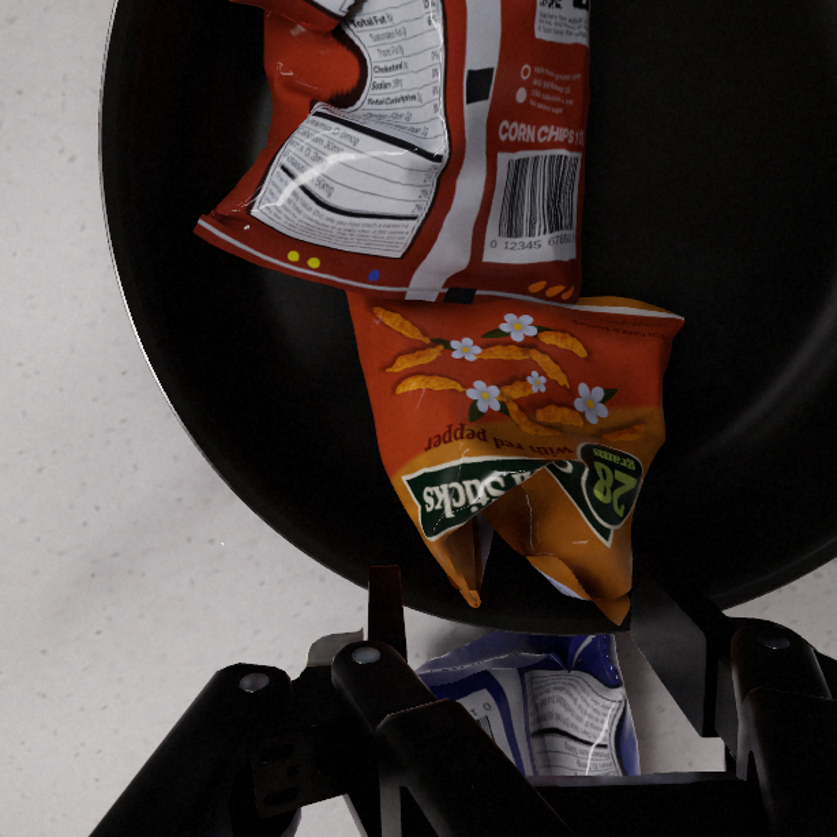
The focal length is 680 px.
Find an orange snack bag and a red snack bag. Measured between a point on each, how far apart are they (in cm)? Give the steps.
Orange snack bag: at (565, 477), depth ≈ 19.8 cm
Red snack bag: at (475, 26), depth ≈ 18.1 cm
Difference across the image ≈ 12.4 cm
Depth difference = 19.8 - 18.1 = 1.7 cm
Distance = sqrt(difference across the image^2 + depth difference^2) = sqrt(12.4^2 + 1.7^2) = 12.5 cm
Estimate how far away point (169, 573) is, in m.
0.281
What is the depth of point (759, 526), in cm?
23.4
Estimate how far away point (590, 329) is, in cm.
22.9
